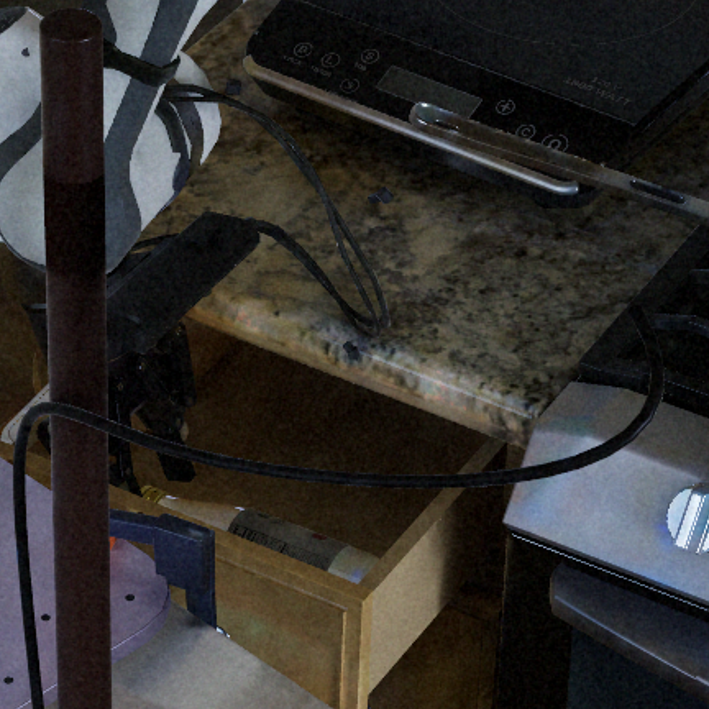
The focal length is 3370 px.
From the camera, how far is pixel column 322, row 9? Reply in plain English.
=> Measured from the camera, pixel column 322, row 9 is 7.9 ft away.
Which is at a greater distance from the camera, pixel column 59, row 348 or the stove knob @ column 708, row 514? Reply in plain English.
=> From the camera's viewpoint, the farther of pixel column 59, row 348 and the stove knob @ column 708, row 514 is the stove knob @ column 708, row 514.
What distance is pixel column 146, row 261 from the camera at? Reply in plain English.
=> The estimated depth of pixel column 146, row 261 from the camera is 7.1 ft.
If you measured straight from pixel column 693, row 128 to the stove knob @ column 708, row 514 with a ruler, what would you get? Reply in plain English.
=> Between pixel column 693, row 128 and the stove knob @ column 708, row 514, the distance is 1.5 ft.
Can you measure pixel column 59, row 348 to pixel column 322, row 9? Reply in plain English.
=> A straight line from pixel column 59, row 348 to pixel column 322, row 9 would be 3.1 ft long.
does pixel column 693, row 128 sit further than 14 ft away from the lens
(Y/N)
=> N
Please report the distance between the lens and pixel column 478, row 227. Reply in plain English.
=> The depth of pixel column 478, row 227 is 7.6 ft.
